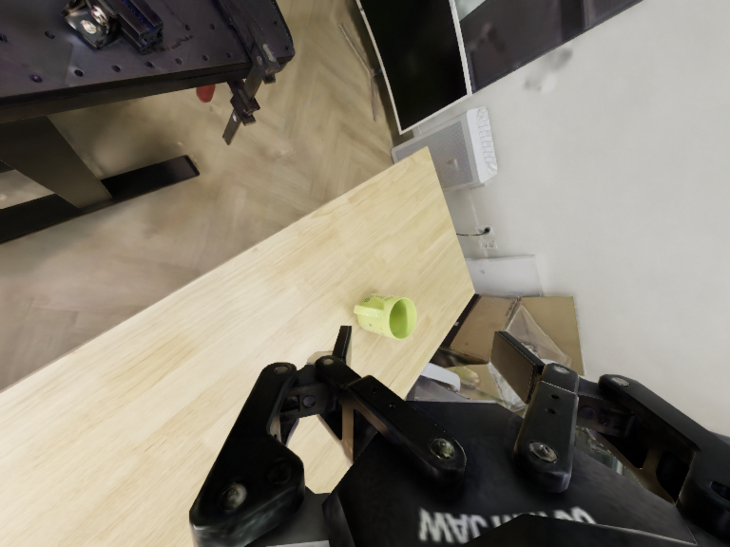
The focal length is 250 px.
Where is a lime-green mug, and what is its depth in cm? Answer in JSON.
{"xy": [399, 324], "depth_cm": 54.0}
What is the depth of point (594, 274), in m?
1.462
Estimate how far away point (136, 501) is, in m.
0.314
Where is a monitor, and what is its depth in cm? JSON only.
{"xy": [428, 53], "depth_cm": 117.7}
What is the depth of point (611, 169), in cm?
117.3
